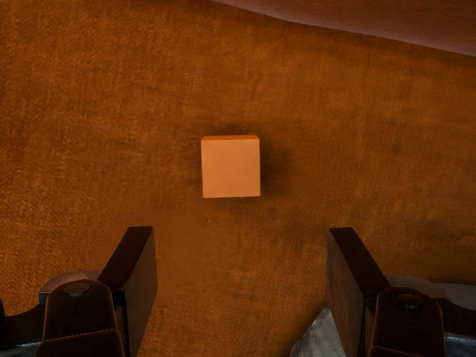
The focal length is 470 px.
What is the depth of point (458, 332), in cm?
8.6
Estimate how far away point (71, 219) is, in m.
0.23
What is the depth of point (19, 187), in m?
0.23
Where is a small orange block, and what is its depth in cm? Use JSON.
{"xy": [231, 176], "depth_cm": 20.1}
